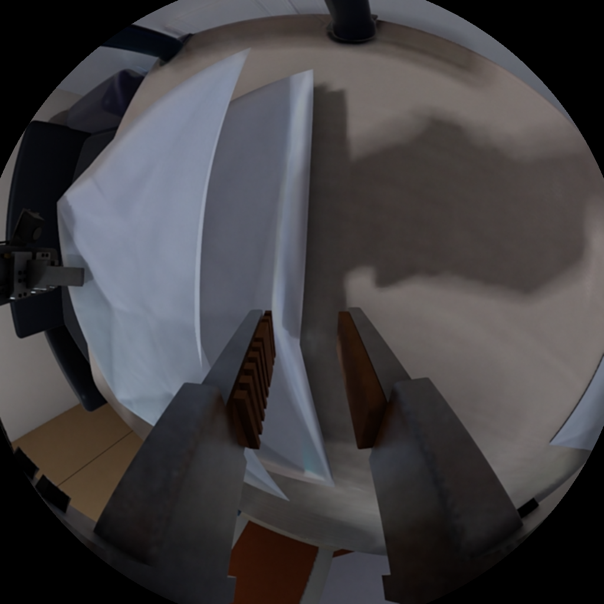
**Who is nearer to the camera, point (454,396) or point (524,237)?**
point (524,237)

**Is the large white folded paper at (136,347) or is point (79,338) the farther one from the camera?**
point (79,338)

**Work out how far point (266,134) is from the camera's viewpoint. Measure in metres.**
about 0.075 metres

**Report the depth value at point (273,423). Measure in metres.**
about 0.113 metres

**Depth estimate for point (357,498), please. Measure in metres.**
about 0.134 metres

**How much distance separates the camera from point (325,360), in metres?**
about 0.116 metres

